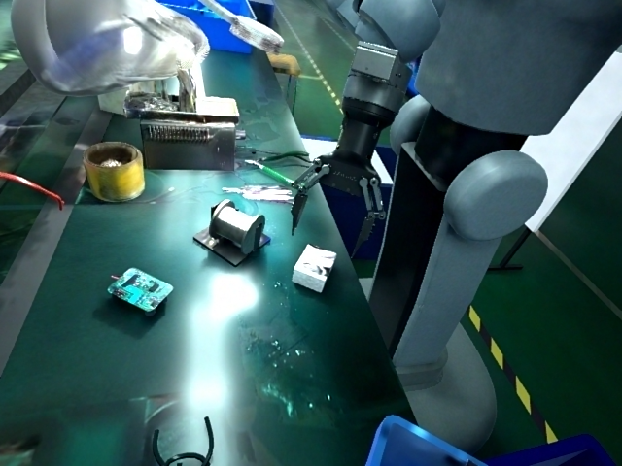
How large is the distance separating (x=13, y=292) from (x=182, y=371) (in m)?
0.219

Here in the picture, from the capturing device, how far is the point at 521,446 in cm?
113.0

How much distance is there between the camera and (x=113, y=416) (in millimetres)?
334

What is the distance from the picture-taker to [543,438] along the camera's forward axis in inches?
45.81

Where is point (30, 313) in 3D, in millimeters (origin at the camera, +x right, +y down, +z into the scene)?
(-308, 88, 395)

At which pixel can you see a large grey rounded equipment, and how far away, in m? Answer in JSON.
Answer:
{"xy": [86, 50], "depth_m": 0.486}

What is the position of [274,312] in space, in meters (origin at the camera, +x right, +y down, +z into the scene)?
(-0.046, 0.101, 0.458)

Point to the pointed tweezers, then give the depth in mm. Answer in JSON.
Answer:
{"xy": [257, 192], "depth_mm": 644}

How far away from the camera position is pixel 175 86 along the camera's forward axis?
3.064 ft

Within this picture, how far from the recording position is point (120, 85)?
0.552 metres

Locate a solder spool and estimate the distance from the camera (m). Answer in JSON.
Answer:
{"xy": [237, 234], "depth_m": 0.485}

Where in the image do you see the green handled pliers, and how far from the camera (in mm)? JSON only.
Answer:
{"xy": [269, 157], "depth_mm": 732}

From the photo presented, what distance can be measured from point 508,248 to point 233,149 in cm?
178.3

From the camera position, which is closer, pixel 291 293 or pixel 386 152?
pixel 291 293

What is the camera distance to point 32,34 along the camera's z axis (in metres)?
0.474

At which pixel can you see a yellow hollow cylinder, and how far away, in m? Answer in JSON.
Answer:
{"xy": [125, 182], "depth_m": 0.539}

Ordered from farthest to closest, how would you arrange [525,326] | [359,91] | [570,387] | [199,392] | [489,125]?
[525,326], [570,387], [489,125], [359,91], [199,392]

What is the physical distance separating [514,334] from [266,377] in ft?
4.684

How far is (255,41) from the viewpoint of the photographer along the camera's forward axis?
1.418 feet

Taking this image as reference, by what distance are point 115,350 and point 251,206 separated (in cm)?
30.7

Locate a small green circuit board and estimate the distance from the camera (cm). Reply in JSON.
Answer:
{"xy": [144, 293], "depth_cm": 41.7}

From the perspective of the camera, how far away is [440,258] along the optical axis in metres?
0.607

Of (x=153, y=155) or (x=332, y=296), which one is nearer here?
(x=332, y=296)
